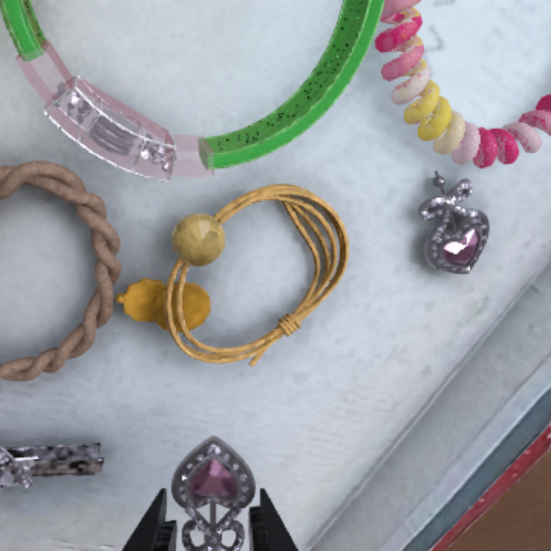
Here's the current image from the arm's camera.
what in-plane offset gets the end effector aligned with the yellow hair tie seen at (x=190, y=242) in the wrist cam view
(in inches) Just the number. Positive means right and up.

-0.2, +2.5

What left-right and up-down translation of the end effector aligns it with the pink yellow spiral hair tie seen at (x=462, y=143), leaving depth alone in inches? Just the number. Positive means right and up.

+2.5, +3.4

